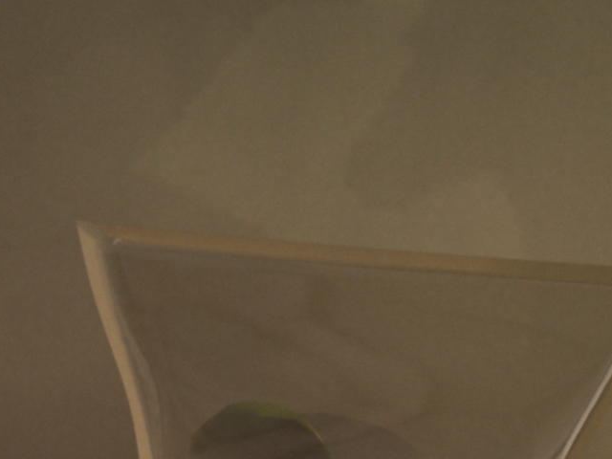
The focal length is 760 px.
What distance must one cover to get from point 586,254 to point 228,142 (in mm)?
60

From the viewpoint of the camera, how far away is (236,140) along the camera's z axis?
4.19 inches

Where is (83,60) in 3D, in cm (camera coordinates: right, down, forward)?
(-2.7, -2.1, 9.4)

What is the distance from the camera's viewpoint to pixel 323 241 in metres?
0.12

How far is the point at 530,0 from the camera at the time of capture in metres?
0.08

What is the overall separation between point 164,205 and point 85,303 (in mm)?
29

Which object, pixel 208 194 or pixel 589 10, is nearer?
pixel 589 10

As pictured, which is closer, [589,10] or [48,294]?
[589,10]

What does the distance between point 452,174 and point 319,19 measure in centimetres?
3.4

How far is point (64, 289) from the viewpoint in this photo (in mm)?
130

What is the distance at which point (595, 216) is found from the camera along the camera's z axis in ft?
0.37

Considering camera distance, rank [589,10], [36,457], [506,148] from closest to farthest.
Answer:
[589,10] < [506,148] < [36,457]

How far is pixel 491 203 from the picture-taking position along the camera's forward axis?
115mm

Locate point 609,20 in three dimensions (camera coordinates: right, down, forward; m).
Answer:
(0.035, -0.024, 0.085)

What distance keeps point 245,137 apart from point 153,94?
14 mm

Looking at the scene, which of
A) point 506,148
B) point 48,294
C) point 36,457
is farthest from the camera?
point 36,457

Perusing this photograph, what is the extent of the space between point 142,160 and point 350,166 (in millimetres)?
30

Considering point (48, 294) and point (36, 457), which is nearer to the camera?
point (48, 294)

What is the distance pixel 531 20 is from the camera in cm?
8.7

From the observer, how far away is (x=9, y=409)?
15.4 cm

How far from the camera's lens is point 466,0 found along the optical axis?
0.09m

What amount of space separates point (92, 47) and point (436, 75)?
4.3cm

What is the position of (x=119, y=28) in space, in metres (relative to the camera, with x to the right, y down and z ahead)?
(-0.022, -0.024, 0.090)
